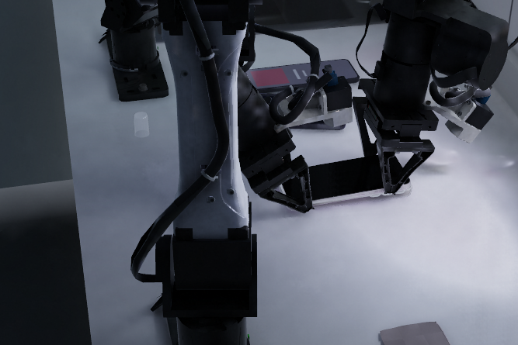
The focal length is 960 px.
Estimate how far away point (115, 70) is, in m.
1.361
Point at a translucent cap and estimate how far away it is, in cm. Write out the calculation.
Pixel: (143, 120)
Edge pixels: (140, 111), (142, 137)
Span in the image = sqrt((142 - 140)^2 + (137 - 111)^2) = 26 px
True span ≈ 3.3 cm
Distance = focal length * true span / span in the image = 960 * 3.3 / 26 = 121.8 cm
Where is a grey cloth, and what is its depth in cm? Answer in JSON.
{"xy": [425, 341], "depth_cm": 90.5}
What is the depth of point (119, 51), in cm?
134.7
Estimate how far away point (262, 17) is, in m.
2.066
